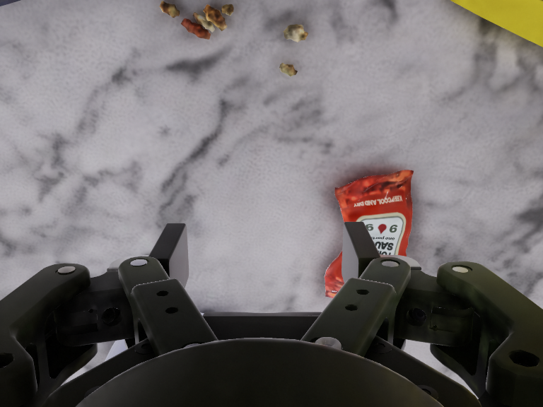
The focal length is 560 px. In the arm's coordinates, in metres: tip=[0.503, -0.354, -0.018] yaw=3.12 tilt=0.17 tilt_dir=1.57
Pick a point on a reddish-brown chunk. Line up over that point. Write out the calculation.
Reddish-brown chunk: pixel (203, 32)
Going straight down, the gripper lands at: (266, 188)
Gap right in the picture ~ -0.024 m
Gap up in the picture ~ 0.068 m
Picture right, in the arm's axes = (cos(yaw), sin(yaw)) = (cos(3.12), sin(3.12)) = (-1.000, 0.022)
Picture up, in the arm's axes = (-sin(yaw), cos(yaw)) = (-0.022, -1.000)
Move = gap right * picture right + gap up * picture up = -0.024 * (-1.000, 0.022) + 0.068 * (-0.022, -1.000) = (0.023, -0.069) m
Goal = tip + move = (0.503, -0.354) + (0.023, -0.069) = (0.526, -0.423) m
Length of the move = sqrt(0.023**2 + (-0.069)**2) = 0.073 m
Lined up to begin with (within 0.02 m)? 0.073 >= 0.02, so no
